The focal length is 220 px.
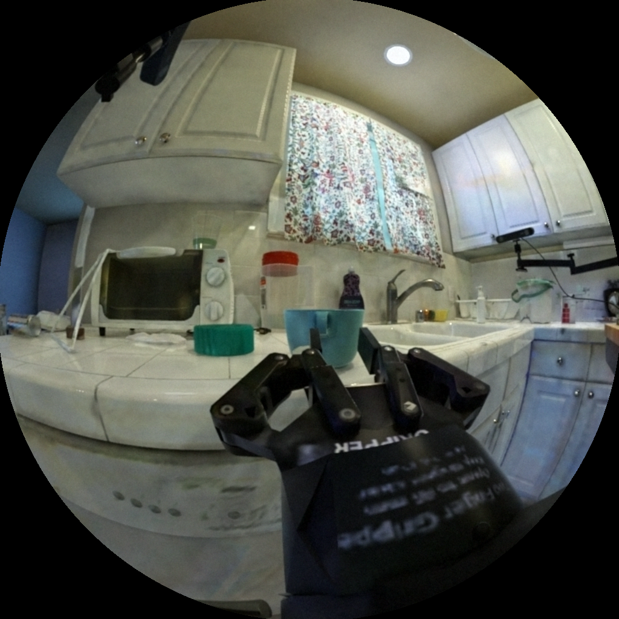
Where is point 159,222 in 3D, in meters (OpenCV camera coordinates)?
(-0.561, -0.325, 0.626)

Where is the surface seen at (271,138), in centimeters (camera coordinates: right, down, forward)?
(-10.8, -48.9, 47.2)

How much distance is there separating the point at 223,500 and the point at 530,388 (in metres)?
1.134

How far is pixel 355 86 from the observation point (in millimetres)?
842

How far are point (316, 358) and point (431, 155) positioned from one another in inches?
79.83

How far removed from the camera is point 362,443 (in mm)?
64

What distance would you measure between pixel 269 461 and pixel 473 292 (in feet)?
5.992

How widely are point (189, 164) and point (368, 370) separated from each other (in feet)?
2.196

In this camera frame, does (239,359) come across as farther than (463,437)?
Yes

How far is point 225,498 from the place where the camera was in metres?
0.136

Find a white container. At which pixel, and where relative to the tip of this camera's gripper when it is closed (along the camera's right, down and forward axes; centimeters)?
[540,295], offset (113.4, -9.5, 45.3)

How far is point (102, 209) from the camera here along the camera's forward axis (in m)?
0.514

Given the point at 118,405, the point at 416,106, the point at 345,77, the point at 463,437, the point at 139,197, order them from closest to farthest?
1. the point at 463,437
2. the point at 118,405
3. the point at 139,197
4. the point at 345,77
5. the point at 416,106

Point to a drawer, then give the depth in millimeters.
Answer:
(543, 359), 500 millimeters

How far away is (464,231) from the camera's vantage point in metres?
1.139

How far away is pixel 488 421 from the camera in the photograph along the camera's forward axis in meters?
0.375

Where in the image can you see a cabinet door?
(219,112)

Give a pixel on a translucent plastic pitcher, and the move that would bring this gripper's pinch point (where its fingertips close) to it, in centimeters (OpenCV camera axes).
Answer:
(275, 286), offset (-12.5, -9.3, 45.5)

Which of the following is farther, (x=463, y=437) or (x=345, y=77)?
(x=345, y=77)

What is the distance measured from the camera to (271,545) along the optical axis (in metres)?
0.151

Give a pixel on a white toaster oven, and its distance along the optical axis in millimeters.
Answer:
[133,280], 374 millimeters

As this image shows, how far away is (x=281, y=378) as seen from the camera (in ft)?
0.384
